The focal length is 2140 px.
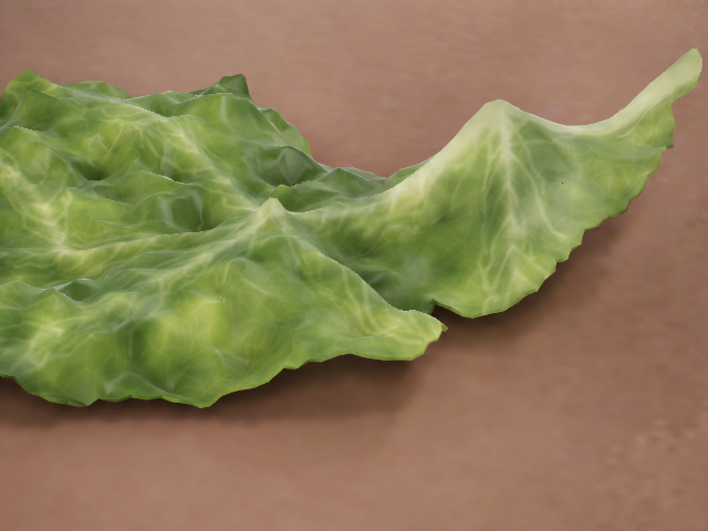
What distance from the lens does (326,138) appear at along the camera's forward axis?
488 mm

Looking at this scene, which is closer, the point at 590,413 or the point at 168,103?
the point at 590,413

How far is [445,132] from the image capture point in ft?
1.62

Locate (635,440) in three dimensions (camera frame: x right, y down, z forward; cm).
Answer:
(5.2, 3.3, 39.9)

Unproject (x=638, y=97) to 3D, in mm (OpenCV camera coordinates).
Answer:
(60, -35, 454)

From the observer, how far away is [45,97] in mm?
464

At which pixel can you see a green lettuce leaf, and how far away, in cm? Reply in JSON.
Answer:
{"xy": [134, 216], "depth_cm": 43.1}

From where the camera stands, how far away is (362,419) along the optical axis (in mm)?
398

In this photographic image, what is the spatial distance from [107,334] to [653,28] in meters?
0.21

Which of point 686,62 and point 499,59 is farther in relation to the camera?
point 499,59

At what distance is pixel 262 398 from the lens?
1.318ft

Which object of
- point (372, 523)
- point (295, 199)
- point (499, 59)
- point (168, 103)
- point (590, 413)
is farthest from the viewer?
point (499, 59)

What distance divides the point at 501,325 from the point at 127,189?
0.267 feet

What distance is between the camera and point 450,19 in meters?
0.55

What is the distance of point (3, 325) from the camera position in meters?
0.39

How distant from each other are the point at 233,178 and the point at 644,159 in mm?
84

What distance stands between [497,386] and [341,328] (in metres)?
0.03

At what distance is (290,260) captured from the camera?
1.349 ft
